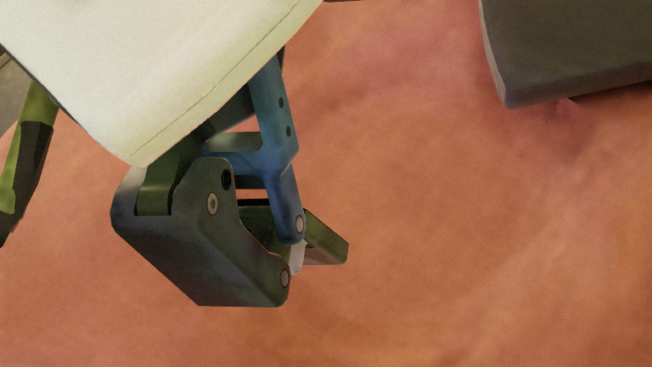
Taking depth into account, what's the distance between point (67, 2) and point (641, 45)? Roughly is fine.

approx 34 cm

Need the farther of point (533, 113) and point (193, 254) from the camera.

Point (533, 113) is the more distant one.

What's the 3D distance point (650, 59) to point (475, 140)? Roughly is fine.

It comes to 8 cm.

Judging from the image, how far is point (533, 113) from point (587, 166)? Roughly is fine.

Around 4 cm.

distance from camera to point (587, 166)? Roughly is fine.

63 cm from the camera.

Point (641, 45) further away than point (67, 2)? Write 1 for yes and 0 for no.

1

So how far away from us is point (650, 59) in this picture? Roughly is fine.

The camera is 62 cm from point (650, 59).

